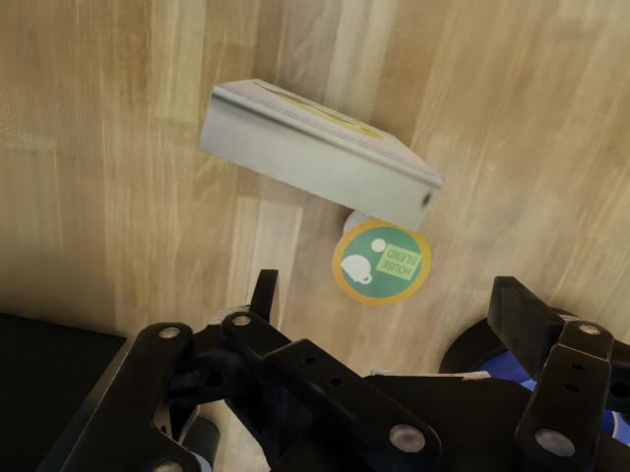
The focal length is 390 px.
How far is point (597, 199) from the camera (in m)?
0.236
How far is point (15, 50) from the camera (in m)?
0.205
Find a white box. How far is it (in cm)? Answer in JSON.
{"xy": [324, 135], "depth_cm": 12.6}
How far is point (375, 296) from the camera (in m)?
0.211
